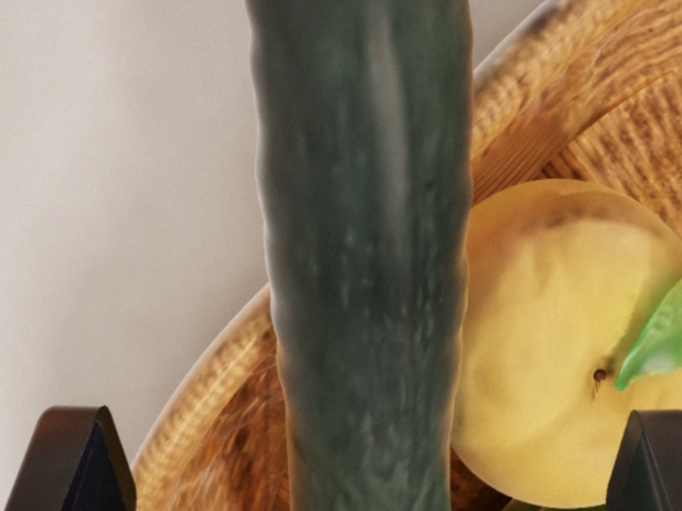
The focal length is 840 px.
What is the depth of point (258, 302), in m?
0.171
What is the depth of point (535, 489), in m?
0.194
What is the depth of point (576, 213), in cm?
18.6
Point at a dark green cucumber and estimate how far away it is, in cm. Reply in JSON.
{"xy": [389, 120], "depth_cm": 11.9}
